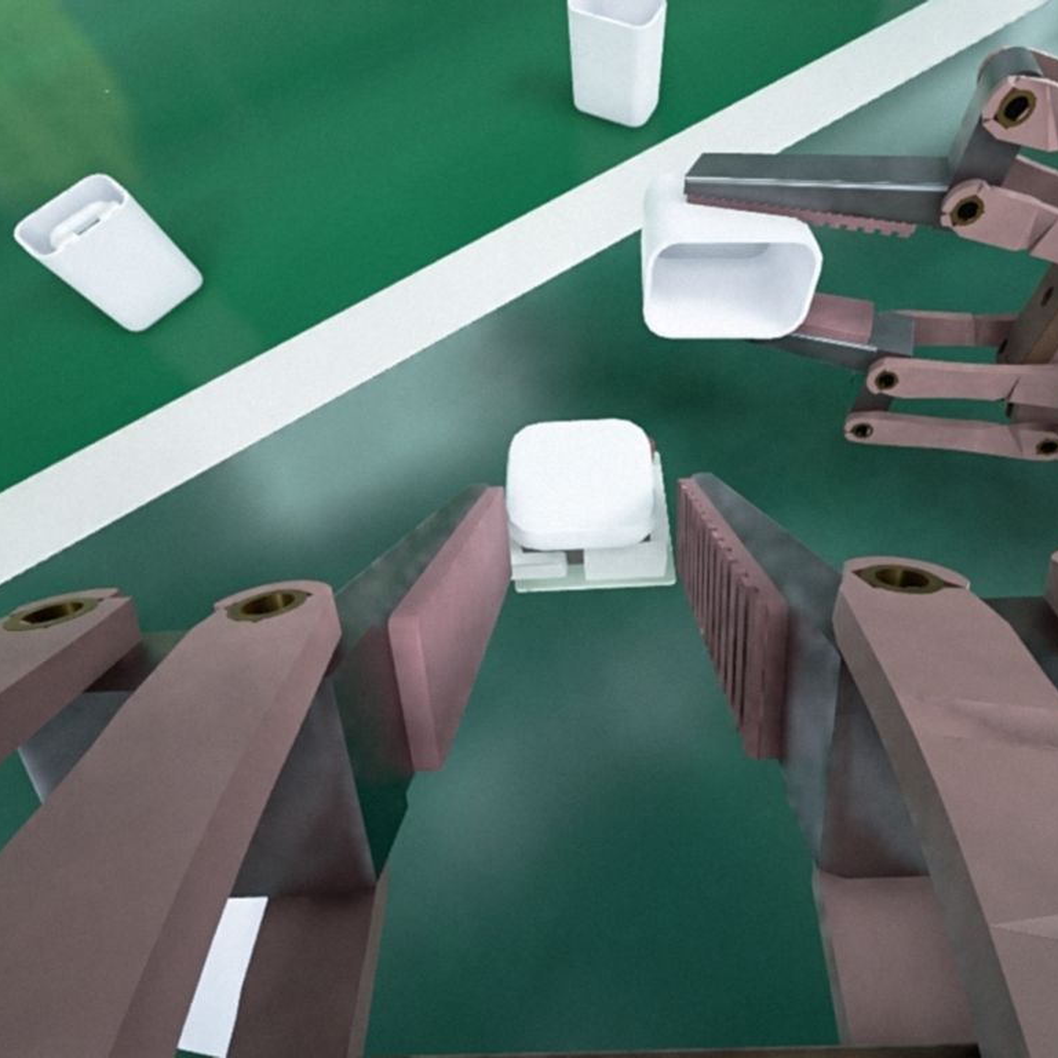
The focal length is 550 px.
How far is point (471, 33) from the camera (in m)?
0.32
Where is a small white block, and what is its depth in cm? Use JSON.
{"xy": [599, 504], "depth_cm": 10.9}
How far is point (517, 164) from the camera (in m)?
0.29
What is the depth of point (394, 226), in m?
0.28
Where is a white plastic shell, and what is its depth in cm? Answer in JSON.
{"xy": [701, 255], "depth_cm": 17.9}
